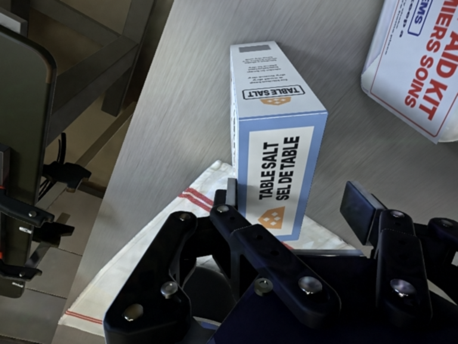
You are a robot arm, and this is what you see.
From the hand camera's perspective, the spot at (283, 49) is offset from the gripper centerline by 88 mm up.
Between the spot at (81, 157) and the spot at (206, 163), the end-of-arm tool is nearest to the spot at (206, 163).
The along-axis distance from the fingertips to the spot at (283, 49) works out to 142 mm.
